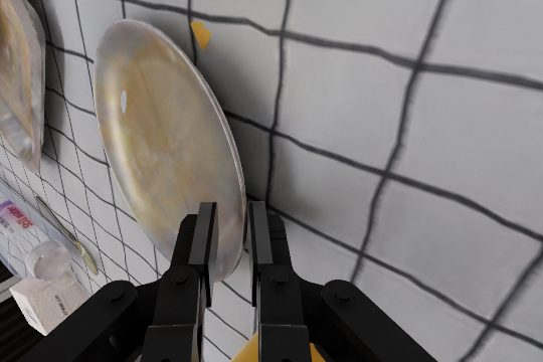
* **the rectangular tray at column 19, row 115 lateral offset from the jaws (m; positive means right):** -0.206
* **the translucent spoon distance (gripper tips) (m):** 0.297
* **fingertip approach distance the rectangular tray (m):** 0.208
